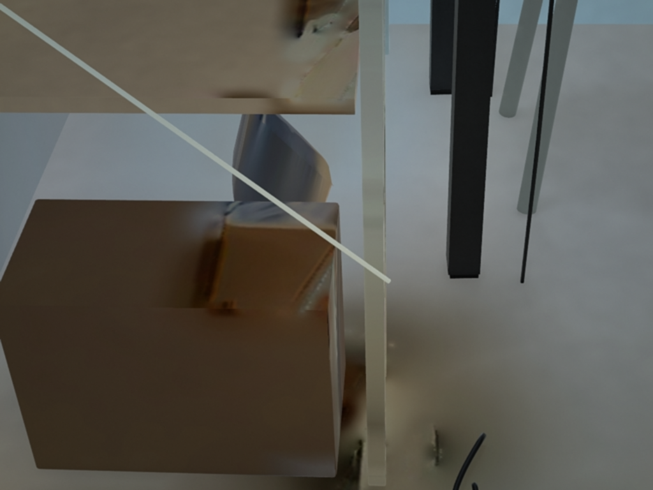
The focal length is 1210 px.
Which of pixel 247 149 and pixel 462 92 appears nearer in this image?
pixel 247 149

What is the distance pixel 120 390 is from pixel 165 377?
0.181 feet

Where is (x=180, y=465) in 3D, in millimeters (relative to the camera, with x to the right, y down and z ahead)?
(-162, 245, 1339)

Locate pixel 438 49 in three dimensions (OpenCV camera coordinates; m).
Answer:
(0.177, -0.308, 1.902)

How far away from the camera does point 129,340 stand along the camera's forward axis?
122.3 centimetres

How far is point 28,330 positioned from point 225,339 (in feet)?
0.660

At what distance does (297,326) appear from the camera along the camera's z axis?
119.6cm

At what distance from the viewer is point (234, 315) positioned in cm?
119.2

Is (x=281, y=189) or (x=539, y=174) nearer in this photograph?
(x=281, y=189)

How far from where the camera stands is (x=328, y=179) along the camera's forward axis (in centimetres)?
135.7

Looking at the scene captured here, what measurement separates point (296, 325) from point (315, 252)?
0.093 metres

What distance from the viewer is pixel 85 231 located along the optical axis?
1292 mm

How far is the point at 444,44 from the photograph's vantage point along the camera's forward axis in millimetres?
1897

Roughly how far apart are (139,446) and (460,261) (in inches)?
19.58

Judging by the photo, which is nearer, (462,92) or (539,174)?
(462,92)

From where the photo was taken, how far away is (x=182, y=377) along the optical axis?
4.106 feet

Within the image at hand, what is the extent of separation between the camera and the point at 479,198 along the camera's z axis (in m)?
1.511
